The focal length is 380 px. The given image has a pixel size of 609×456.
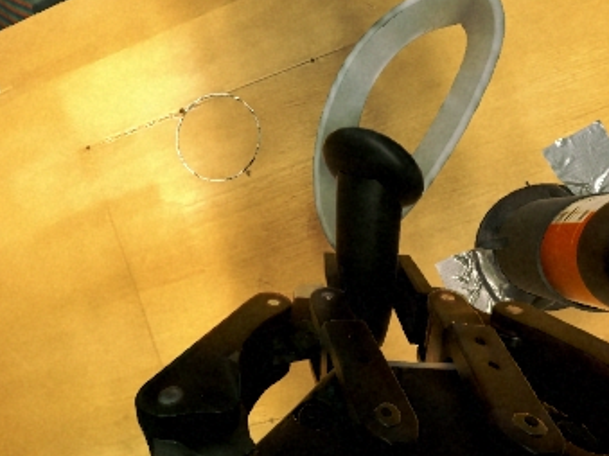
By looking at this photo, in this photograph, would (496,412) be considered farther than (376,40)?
No

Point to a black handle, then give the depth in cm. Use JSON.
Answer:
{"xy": [344, 173], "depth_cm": 14.4}

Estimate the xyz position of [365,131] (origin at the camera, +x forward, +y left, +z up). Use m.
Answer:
(0.134, -0.020, 0.033)

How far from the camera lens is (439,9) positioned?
15.6 cm

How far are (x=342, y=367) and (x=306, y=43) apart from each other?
325 millimetres

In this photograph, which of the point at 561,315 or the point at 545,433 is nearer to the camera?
the point at 545,433

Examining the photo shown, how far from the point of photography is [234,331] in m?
0.102

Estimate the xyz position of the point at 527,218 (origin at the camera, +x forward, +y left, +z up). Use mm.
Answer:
(295, -162, 6)

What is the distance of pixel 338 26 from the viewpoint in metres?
0.345

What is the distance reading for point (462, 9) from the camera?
15.6 centimetres

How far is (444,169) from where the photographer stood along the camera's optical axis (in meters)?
0.337

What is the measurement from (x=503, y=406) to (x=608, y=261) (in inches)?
7.16

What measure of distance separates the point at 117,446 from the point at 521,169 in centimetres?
45.3

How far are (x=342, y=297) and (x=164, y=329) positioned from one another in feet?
0.913

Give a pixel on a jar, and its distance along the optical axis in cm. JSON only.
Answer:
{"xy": [591, 225], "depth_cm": 22.7}

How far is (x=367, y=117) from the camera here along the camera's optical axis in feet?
1.121

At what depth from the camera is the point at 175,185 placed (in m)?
0.350

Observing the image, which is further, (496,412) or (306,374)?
(306,374)

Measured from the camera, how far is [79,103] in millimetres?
357
